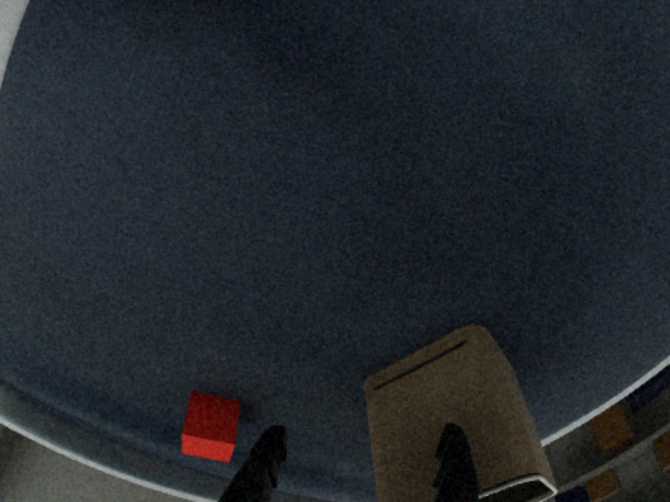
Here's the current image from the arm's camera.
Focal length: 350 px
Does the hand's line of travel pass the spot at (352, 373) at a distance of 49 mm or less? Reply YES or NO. YES.
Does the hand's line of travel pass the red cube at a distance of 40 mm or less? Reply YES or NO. NO.
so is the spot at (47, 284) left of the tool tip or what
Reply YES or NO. YES.
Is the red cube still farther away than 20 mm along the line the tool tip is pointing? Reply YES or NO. YES.
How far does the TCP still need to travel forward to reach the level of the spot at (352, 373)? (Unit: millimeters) Approximately 60 mm.
